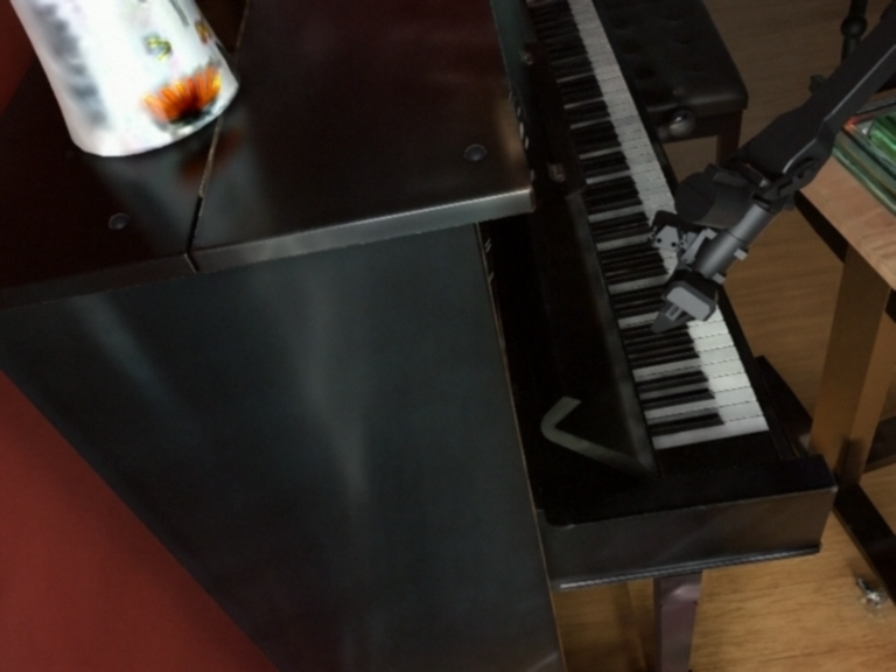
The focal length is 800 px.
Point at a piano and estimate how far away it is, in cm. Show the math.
Position in the image: (343, 142)
Opposite edges: (218, 138), (509, 84)
Apparent size = sqrt((509 - 218)^2 + (138 - 84)^2) = 296 px
Real size ≈ 21.6 cm
Depth = focal length * real size / apparent size = 800 * 21.6 / 296 = 58.4 cm
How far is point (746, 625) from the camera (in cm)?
156.3
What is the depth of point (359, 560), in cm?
83.7
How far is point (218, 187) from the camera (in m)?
0.55
